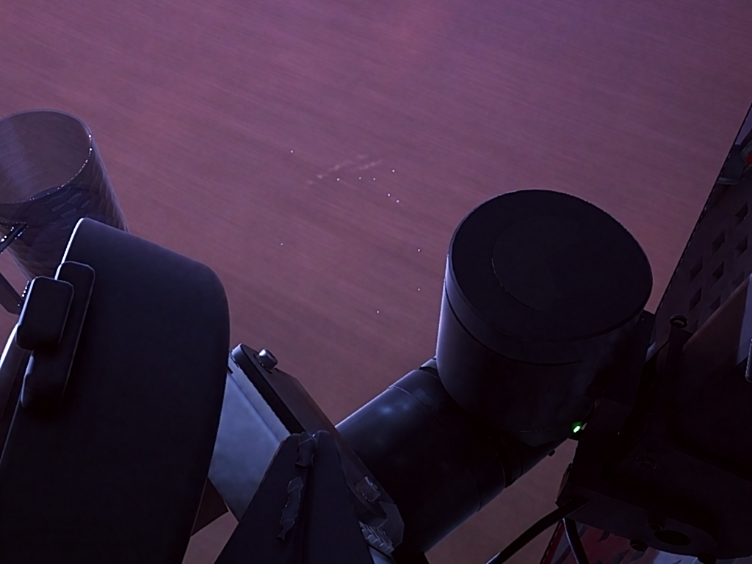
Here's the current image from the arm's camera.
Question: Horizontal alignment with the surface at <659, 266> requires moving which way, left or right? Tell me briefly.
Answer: Right, as far as I can tell.

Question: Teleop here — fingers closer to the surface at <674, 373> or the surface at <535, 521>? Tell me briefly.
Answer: The closer one is the surface at <674, 373>.

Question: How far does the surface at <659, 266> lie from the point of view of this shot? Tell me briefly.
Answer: About 51 centimeters from the camera.

